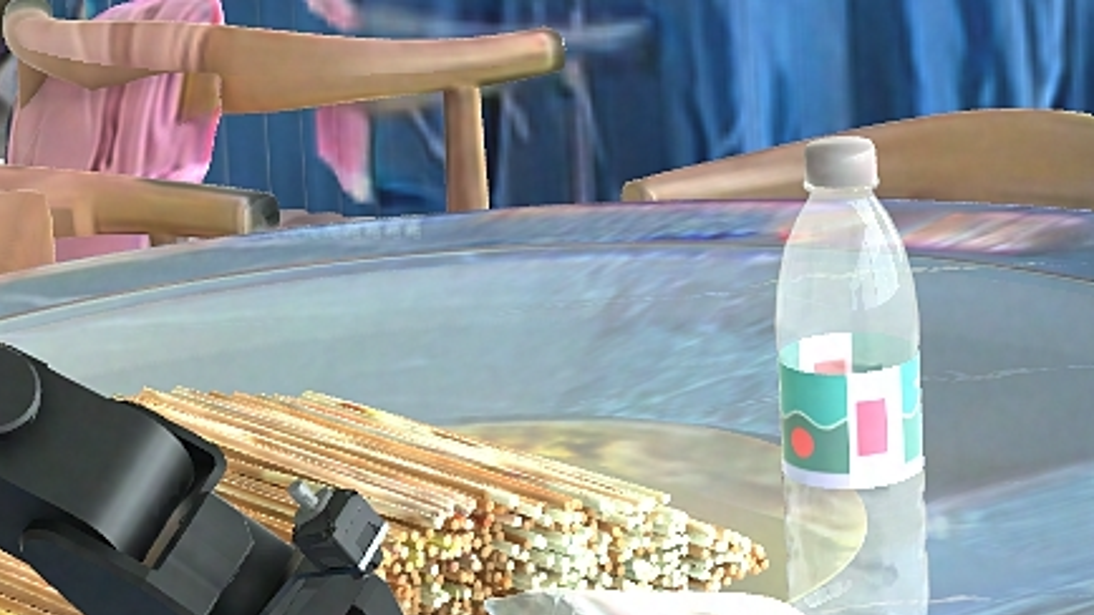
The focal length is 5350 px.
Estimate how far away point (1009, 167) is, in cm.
361.8
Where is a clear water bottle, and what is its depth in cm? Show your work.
Location: (825, 291)
Edge pixels: (781, 416), (919, 411)
Apparent size = √((919 - 781)² + (416 - 411)²) = 138 px
Actual size ≈ 6.4 cm
Depth = focal length × actual size / apparent size = 5350 × 6.4 / 138 = 248.1 cm
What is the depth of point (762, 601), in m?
2.496
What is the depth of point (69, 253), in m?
4.009
